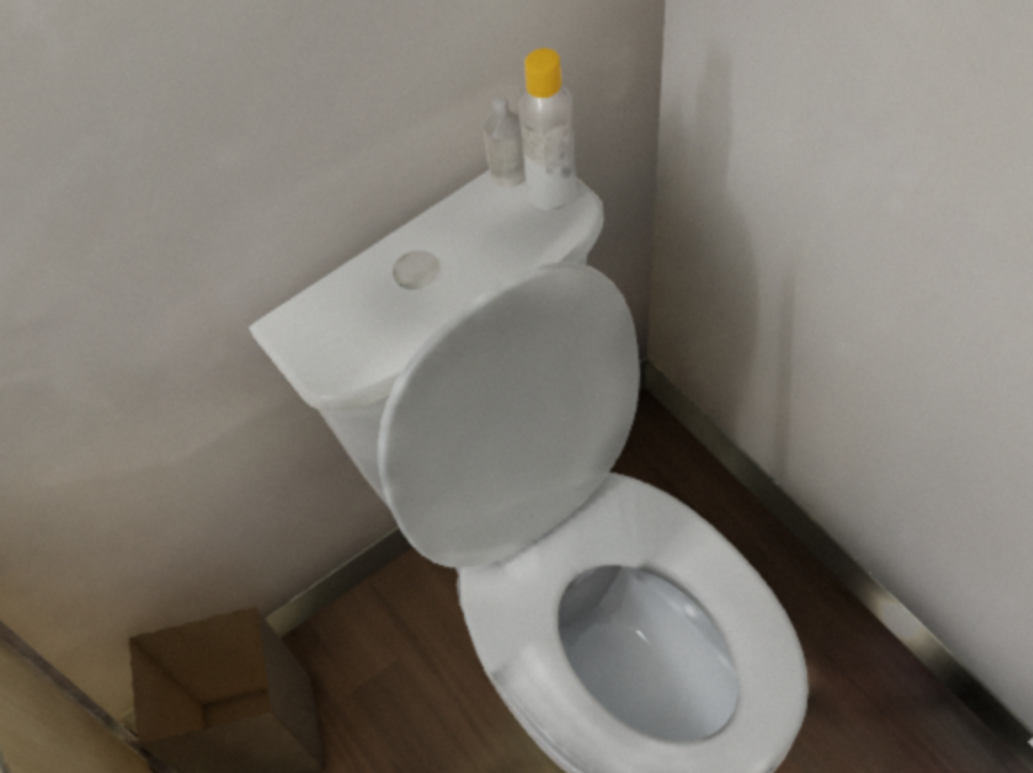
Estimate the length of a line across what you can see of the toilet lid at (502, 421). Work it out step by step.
Actual size ≈ 37.6 cm
Edge pixels: (389, 506), (632, 324)
Size in the image = √((632 − 389)² + (506 − 324)²) = 304 px
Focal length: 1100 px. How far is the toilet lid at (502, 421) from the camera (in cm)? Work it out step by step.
Depth = focal length × actual size / size in the image = 1100 × 37.6 / 304 = 136.1 cm
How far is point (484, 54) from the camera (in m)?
1.270
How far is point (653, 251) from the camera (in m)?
1.793
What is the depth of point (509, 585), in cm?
155.1
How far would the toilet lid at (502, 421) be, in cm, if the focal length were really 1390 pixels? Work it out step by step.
Depth = focal length × actual size / size in the image = 1390 × 37.6 / 304 = 171.9 cm
